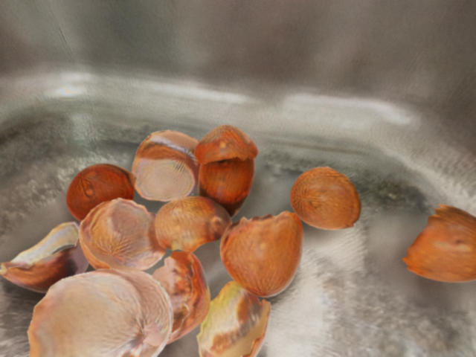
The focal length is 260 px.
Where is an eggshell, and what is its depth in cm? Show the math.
Position in the image: (264, 259)
Edges: (257, 216), (270, 296)
Size in the image = √((270 - 257)² + (296 - 216)²) = 81 px
True size ≈ 3.8 cm
Depth = focal length · true size / size in the image = 260 · 3.8 / 81 = 12.2 cm
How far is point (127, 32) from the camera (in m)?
0.175
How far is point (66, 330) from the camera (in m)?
0.118
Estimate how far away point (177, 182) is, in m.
0.185
